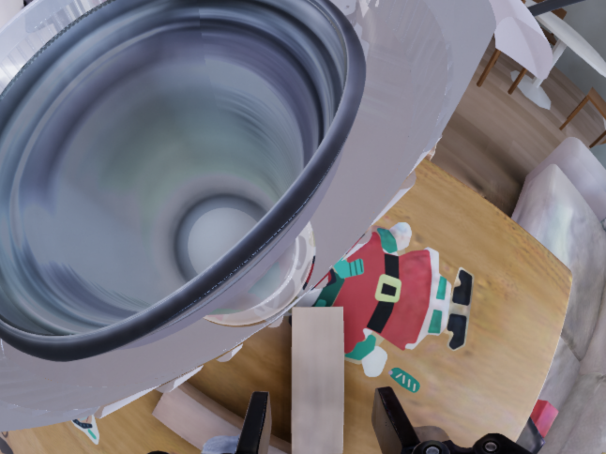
(1) What is the two-direction offset between the gripper axis and the spot at (527, 258) in cm? Reply in plain English.
Solution: The in-plane displacement between the gripper axis and the spot at (527, 258) amounts to 15.2 centimeters right and 5.1 centimeters up.
(2) What is the two-direction offset between the gripper axis and the spot at (329, 302) in cm? Reply in plain English.
Solution: The in-plane displacement between the gripper axis and the spot at (329, 302) amounts to 0.6 centimeters right and 3.6 centimeters up.
(3) From the fingertips, how far forward (along the gripper axis) is the wooden block at (322, 393) in cm? Reply in plain English.
Solution: To be level with the wooden block at (322, 393), the gripper must still advance 0.7 centimeters.
(4) Would the hand remain short of the spot at (527, 258) following a 2 centimeters forward move along its axis?
Solution: Yes.
(5) How far off is the spot at (329, 302) from whoever took this picture in cm? Reply in plain English.
Solution: The spot at (329, 302) appears at a camera distance of 13.6 centimeters.
